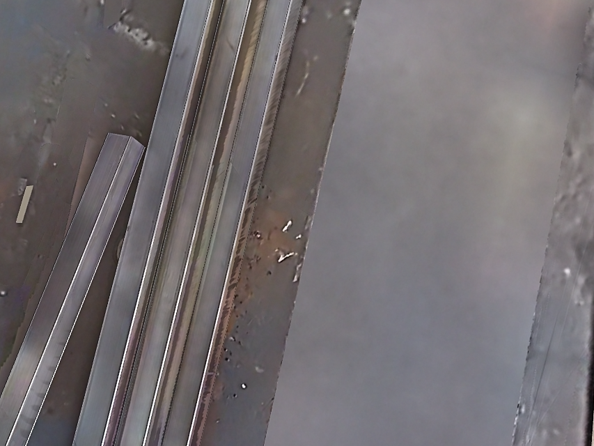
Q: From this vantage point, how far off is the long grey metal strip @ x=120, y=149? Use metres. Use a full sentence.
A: Along the camera's viewing axis, the long grey metal strip @ x=120, y=149 is 1.89 meters out.
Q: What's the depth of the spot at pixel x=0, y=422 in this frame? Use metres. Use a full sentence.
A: From the viewpoint of this photo, the spot at pixel x=0, y=422 is 1.80 meters away.
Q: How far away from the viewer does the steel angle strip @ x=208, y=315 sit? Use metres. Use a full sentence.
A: The distance between the lens and the steel angle strip @ x=208, y=315 is 1.86 meters.
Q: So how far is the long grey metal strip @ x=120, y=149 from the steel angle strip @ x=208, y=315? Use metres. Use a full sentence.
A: distance from the long grey metal strip @ x=120, y=149 to the steel angle strip @ x=208, y=315 is roughly 0.25 meters
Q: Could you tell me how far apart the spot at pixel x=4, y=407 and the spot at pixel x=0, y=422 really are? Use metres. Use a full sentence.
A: Taking depth into account, the spot at pixel x=4, y=407 and the spot at pixel x=0, y=422 are 0.02 meters apart.
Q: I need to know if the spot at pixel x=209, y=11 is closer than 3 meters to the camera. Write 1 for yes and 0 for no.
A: 1
